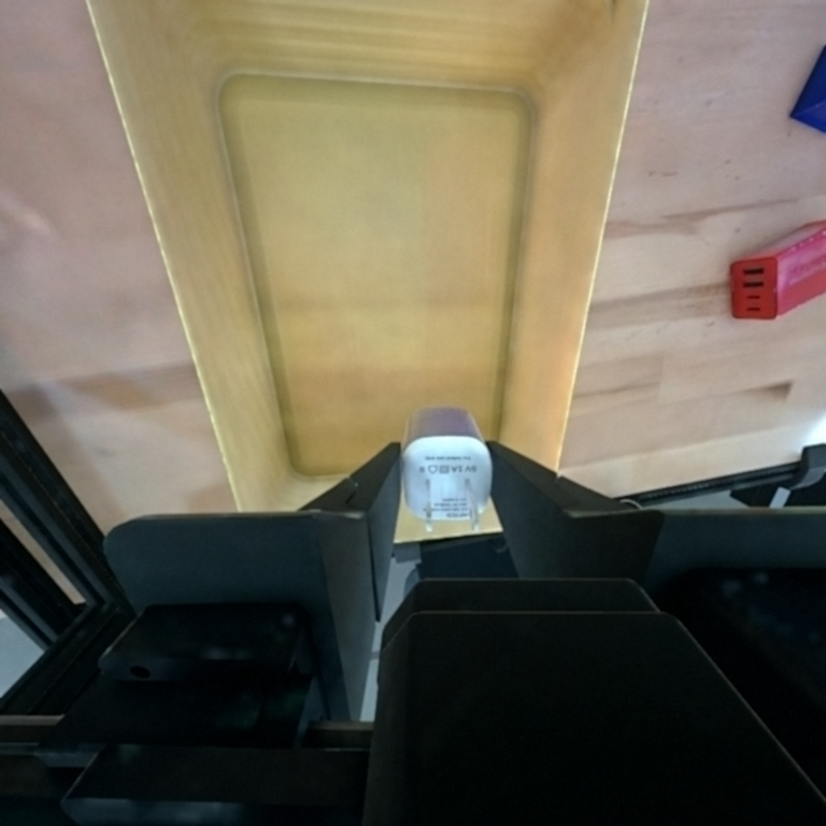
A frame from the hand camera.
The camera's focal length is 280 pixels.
Input: how do i move the hand so it points straight at the red adapter at (782, 279), left/right and up/down
(in millimetres)
Output: 229 to the right and 71 up
Input: What depth would a depth sensor at the camera report for the red adapter at (782, 279)? (in millimetres)
Output: 182
